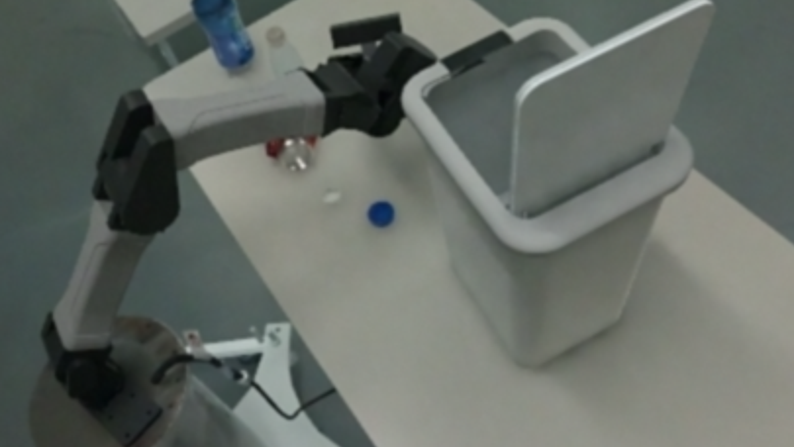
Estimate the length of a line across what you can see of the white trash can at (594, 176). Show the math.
Real size ≈ 31.2 cm
Endpoints: (546, 17), (629, 288)
Apparent size = √((629 − 546)² + (288 − 17)²) = 283 px
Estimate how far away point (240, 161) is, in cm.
115.2
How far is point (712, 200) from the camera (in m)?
0.949
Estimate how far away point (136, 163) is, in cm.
67.7
